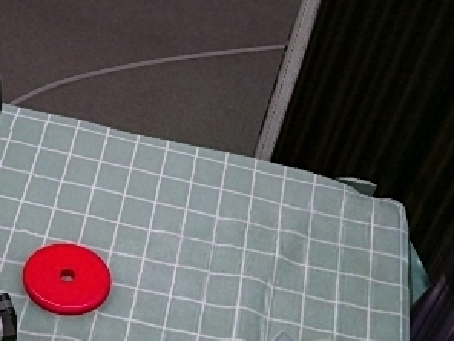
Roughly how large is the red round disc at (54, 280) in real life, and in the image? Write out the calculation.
Real span ≈ 9.8 cm
Opposite edges: (23, 280), (111, 280)
Span in the image = 111 − 23 = 88 px
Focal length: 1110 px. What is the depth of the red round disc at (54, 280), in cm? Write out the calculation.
Distance from the camera = focal length × real span / span in the image = 1110 × 9.8 / 88 = 123.6 cm
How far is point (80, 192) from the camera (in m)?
1.334
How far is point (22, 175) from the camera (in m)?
1.336
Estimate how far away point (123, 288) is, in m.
1.252
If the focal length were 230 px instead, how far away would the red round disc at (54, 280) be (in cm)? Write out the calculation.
Distance from the camera = focal length × real span / span in the image = 230 × 9.8 / 88 = 25.6 cm
